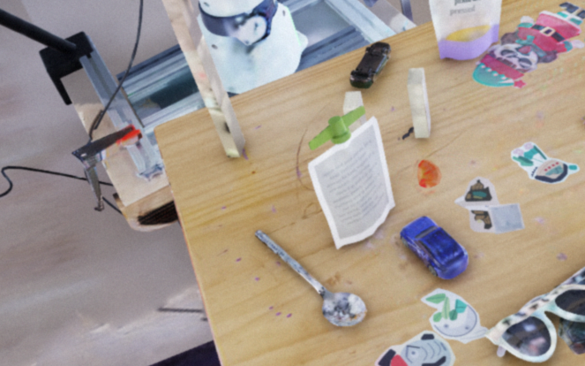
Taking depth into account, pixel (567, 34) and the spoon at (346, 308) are 16.7 in apart.
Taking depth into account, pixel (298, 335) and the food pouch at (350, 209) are 4.8 in apart.
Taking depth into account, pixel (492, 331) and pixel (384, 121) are 11.9 in apart.
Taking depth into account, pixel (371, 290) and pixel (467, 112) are 9.5 in apart.
